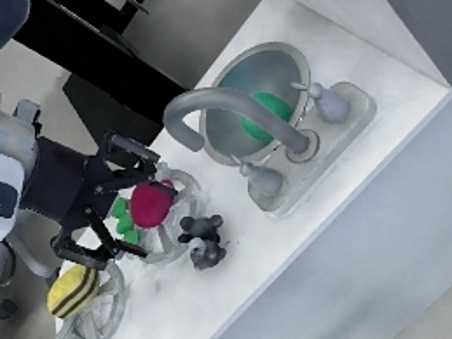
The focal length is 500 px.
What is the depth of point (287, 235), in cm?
53.4
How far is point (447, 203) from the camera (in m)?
0.597
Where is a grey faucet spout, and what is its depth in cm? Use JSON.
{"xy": [227, 95], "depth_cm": 44.9}
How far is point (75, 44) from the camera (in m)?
0.873
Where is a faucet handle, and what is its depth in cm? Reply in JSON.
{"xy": [267, 186], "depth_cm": 52.9}
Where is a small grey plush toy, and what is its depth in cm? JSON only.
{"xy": [206, 252], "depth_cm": 57.3}
